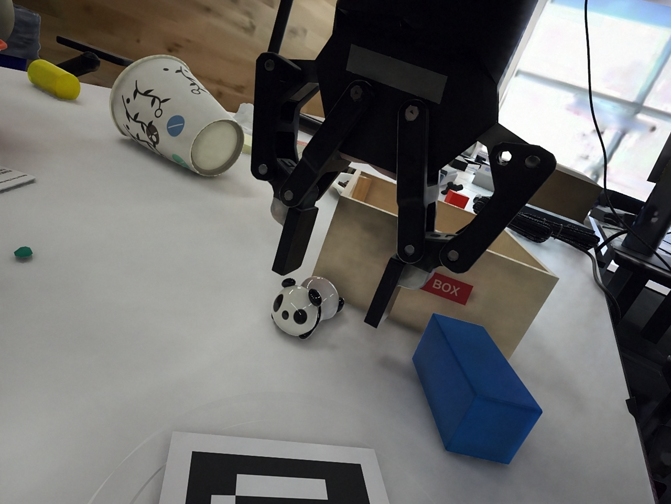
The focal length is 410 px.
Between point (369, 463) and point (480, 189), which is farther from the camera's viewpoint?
point (480, 189)

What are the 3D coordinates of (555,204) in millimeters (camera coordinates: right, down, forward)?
(675, -145, 1246)

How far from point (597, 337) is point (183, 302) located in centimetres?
34.4

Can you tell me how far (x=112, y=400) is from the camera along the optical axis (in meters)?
0.134

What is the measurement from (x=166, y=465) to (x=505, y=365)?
141mm

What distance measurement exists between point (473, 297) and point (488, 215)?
0.090 meters

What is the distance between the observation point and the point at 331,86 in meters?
0.180

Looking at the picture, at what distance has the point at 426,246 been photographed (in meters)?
0.180

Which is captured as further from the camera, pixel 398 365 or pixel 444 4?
pixel 398 365

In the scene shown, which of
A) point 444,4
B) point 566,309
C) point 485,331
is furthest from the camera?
point 566,309

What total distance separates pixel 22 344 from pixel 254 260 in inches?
5.39

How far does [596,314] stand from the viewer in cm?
41.6

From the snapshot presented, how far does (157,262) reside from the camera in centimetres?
22.2

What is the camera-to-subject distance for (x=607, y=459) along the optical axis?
0.197 metres

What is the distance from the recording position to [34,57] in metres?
1.415

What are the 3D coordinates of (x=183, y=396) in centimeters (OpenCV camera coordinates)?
(-5.4, 5.2, 14.6)

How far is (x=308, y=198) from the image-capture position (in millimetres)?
207

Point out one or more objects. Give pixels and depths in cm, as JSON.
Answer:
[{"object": "toy panda", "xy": [289, 313], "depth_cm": 19.3}, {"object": "patterned paper cup", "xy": [175, 113], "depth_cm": 36.4}, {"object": "blue block", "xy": [450, 378], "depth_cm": 17.5}, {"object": "yellow cylinder", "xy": [42, 76], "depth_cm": 47.8}]
